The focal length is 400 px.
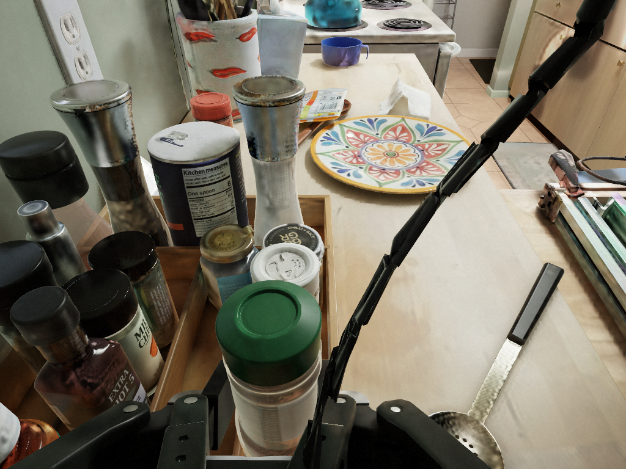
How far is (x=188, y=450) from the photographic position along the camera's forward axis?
0.346 ft

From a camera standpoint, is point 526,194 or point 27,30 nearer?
point 27,30

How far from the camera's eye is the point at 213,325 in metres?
0.383

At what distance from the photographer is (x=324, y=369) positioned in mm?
173

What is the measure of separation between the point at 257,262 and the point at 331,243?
13.6cm

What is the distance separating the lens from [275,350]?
0.140 metres

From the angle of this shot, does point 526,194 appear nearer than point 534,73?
No

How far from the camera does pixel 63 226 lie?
295 millimetres

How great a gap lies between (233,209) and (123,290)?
0.505 feet

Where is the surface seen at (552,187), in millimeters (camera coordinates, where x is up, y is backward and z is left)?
(72, -615, -369)

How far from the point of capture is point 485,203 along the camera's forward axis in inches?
21.90

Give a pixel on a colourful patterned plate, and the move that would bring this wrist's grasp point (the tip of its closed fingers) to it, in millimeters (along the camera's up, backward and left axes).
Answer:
[412,167], offset (172, -436, -172)

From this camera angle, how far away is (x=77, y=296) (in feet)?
0.881

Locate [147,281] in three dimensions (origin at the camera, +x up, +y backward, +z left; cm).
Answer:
(-3.7, -31.6, 13.1)

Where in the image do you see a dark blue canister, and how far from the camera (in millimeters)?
(179, 165), 352 millimeters

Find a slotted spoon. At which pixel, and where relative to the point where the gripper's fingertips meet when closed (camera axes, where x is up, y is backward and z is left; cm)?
(474,437), offset (-8.8, -12.1, -14.1)

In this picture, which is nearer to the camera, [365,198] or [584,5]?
[584,5]

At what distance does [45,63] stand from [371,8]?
1514mm

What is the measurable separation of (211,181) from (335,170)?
0.265 m

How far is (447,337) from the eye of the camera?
15.08 inches
